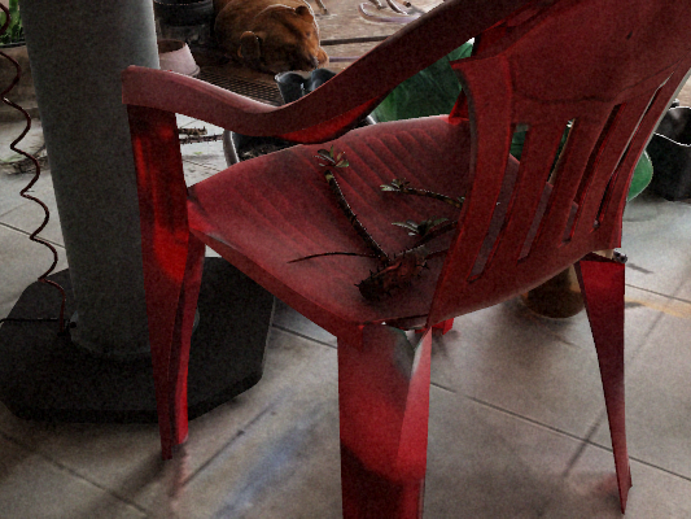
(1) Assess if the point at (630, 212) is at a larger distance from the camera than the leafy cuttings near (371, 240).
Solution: yes
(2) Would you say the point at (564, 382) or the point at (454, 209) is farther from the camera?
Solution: the point at (564, 382)
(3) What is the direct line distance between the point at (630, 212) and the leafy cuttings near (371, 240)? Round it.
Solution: 1.0 m
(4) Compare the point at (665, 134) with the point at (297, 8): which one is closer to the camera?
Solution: the point at (665, 134)
